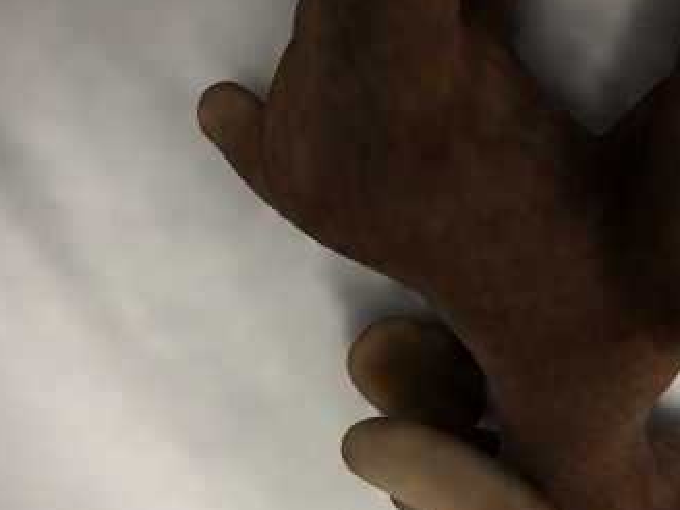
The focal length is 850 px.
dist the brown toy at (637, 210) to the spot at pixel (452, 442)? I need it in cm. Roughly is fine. 7 cm.
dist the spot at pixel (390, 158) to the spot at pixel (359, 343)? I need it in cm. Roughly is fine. 8 cm.
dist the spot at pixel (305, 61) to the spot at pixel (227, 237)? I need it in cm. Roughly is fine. 8 cm.
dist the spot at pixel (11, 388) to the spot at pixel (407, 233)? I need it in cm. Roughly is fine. 15 cm.
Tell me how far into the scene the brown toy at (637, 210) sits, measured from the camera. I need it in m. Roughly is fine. 0.15 m.
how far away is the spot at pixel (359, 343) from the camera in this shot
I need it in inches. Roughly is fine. 9 in.
